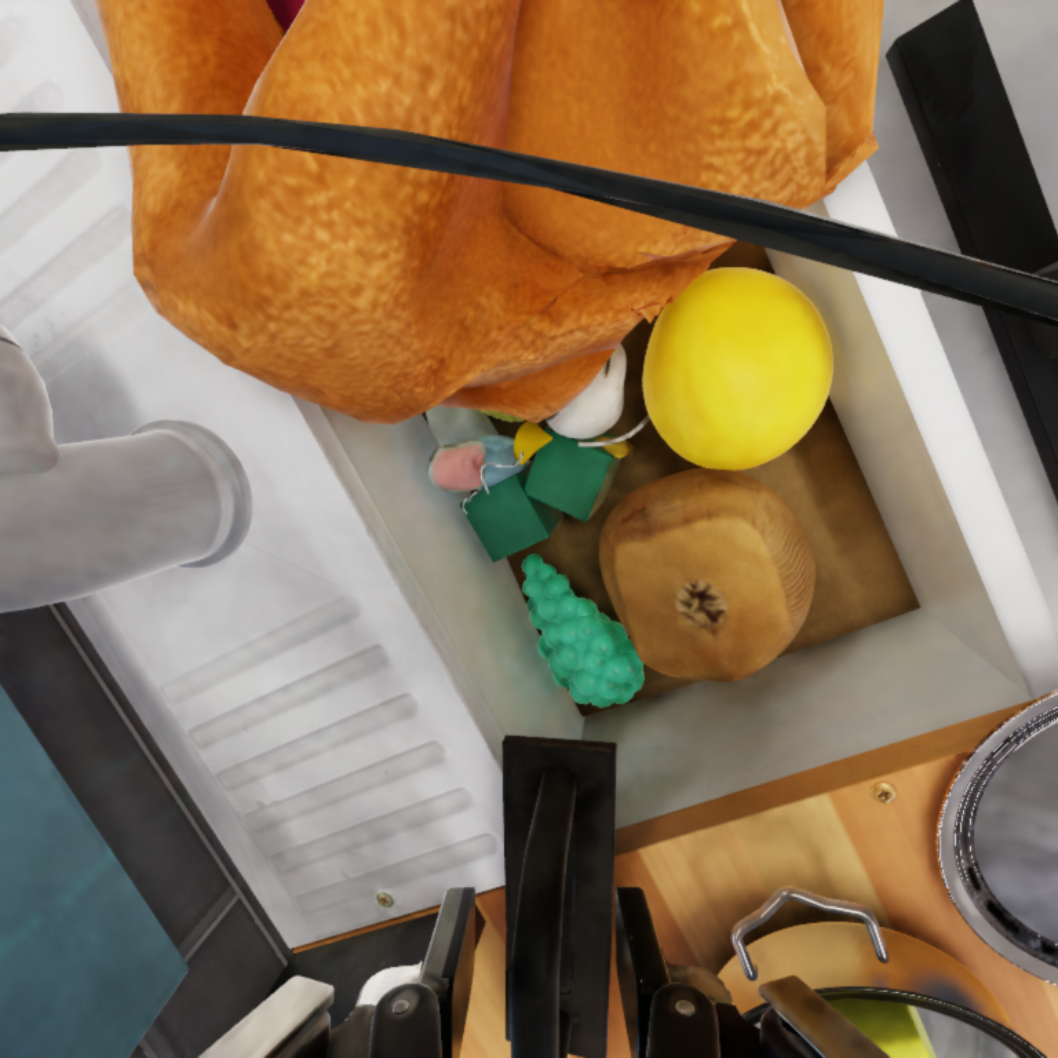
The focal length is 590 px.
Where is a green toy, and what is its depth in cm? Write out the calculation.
Pixel: (579, 637)
Edge pixels: (548, 660), (597, 607)
Apparent size = √((597 - 548)² + (660 - 607)²) = 72 px
True size ≈ 3.2 cm
Depth = focal length × true size / apparent size = 590 × 3.2 / 72 = 26.2 cm
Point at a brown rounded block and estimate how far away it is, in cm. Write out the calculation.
Pixel: (685, 582)
Edge pixels: (663, 478), (759, 669)
Apparent size = √((759 - 663)² + (669 - 478)²) = 214 px
True size ≈ 7.3 cm
Depth = focal length × true size / apparent size = 590 × 7.3 / 214 = 20.1 cm
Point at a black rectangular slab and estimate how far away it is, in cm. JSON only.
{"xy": [557, 795], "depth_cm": 16.5}
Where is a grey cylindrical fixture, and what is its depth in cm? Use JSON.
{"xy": [29, 537], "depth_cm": 12.4}
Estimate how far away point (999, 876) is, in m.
0.163
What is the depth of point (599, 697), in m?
0.247
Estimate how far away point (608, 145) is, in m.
0.152
